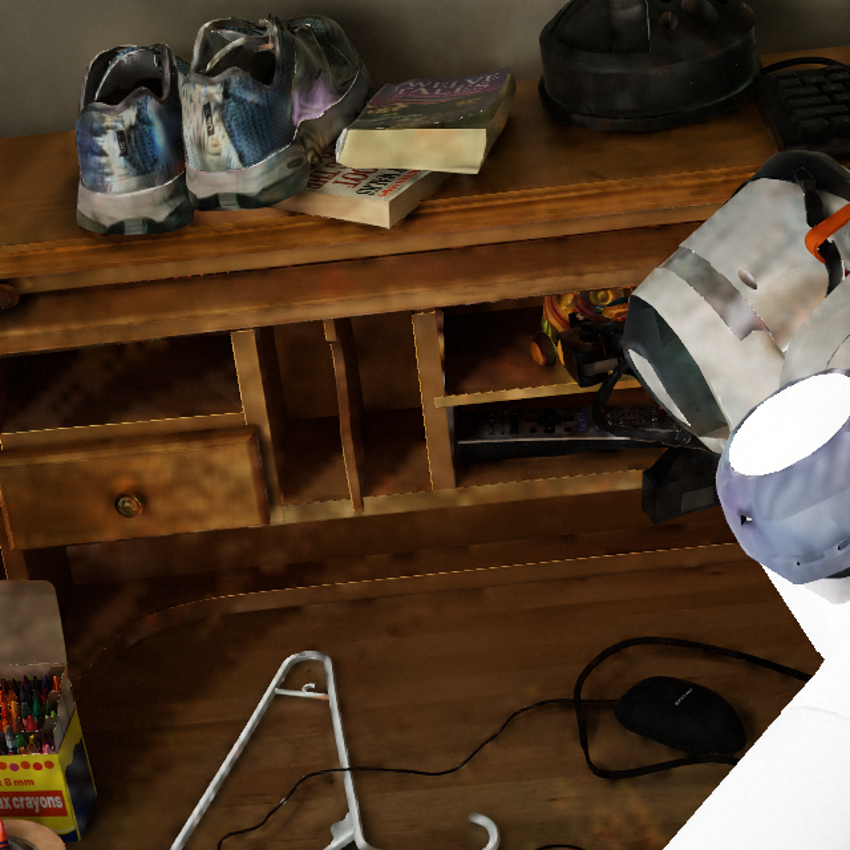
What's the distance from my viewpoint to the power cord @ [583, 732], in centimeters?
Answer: 174
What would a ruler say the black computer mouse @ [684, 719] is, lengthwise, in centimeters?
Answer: 10
